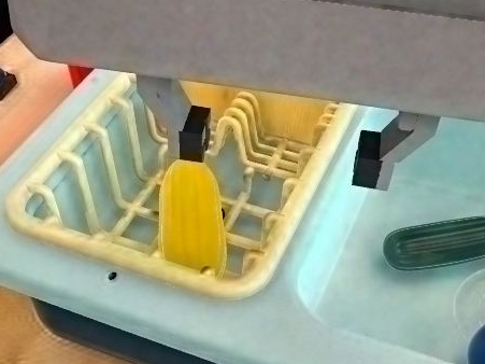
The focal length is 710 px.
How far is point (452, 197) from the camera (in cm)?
41.4
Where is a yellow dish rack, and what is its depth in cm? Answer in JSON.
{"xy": [299, 122], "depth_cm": 40.5}
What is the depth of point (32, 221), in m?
0.317
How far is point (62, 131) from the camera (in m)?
0.372
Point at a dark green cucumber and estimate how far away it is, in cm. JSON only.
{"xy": [399, 249], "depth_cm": 36.0}
